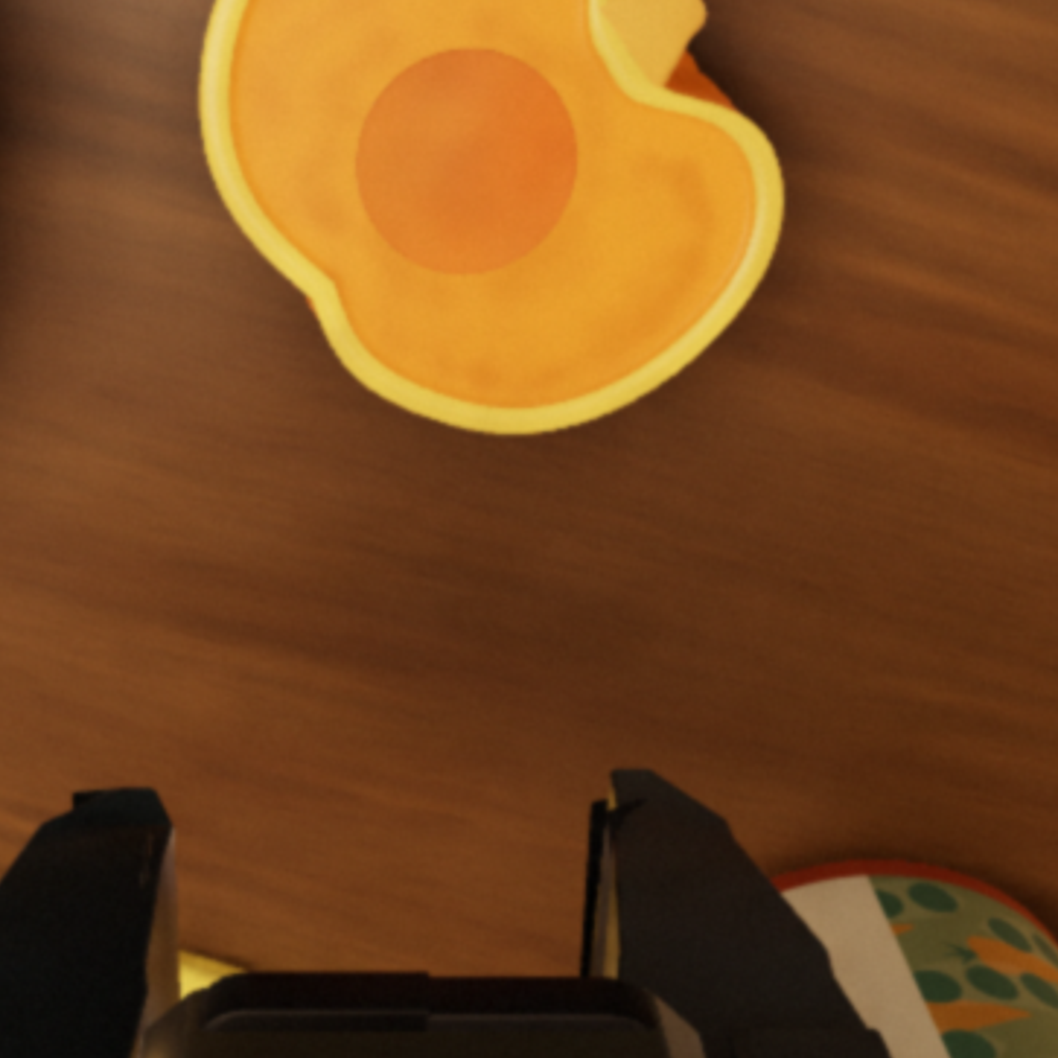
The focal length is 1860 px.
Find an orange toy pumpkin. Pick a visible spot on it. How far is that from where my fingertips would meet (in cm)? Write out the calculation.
Where the fingertips would meet: at (381, 905), depth ~ 16.6 cm
Orange toy pumpkin: at (406, 158), depth ~ 17.8 cm
Forward = object depth - fingertip depth = 17.8 - 16.6 = 1.2 cm
Right of the fingertips ~ 0.3 cm
Down from the fingertips ~ -7.0 cm
Straight-line distance = sqrt(forward**2 + right**2 + down**2) = sqrt(1.2**2 + 0.3**2 + (-7.0)**2) = 7.1 cm
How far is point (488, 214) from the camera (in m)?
0.18
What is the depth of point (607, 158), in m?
0.18
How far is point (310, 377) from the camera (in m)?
0.22
